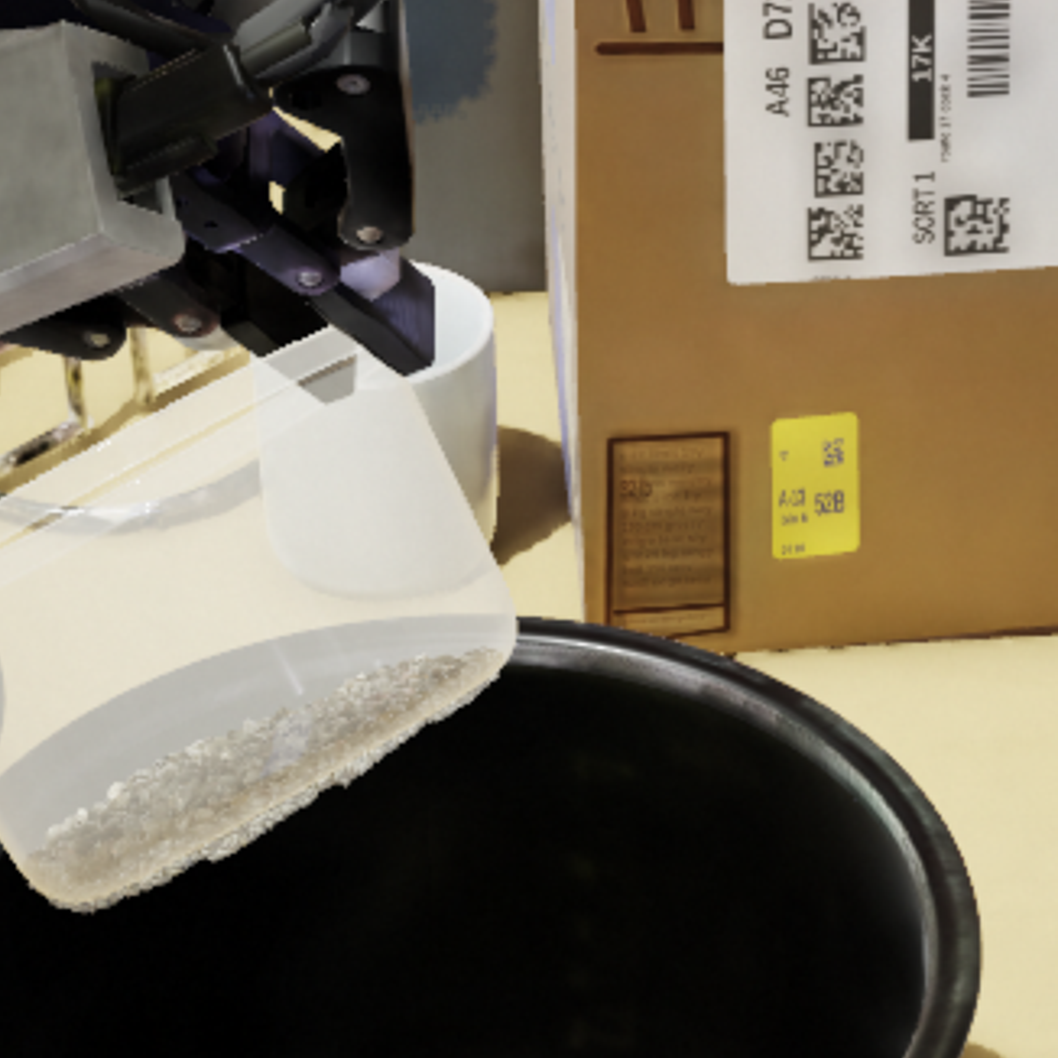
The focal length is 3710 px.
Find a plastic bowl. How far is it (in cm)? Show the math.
Position in the image: (228, 627)
Opposite edges: (107, 440), (301, 790)
Size in pixels = √((301 − 107)² + (790 − 440)²) = 400 px
Physical size ≈ 7.9 cm
Distance from the camera = focal length × physical size ÷ size in pixels = 3710 × 7.9 ÷ 400 = 73.3 cm
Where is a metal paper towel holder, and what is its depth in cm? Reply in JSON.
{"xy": [53, 439], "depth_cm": 124.7}
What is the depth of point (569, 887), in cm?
95.2
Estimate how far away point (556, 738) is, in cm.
93.0
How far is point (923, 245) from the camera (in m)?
1.09
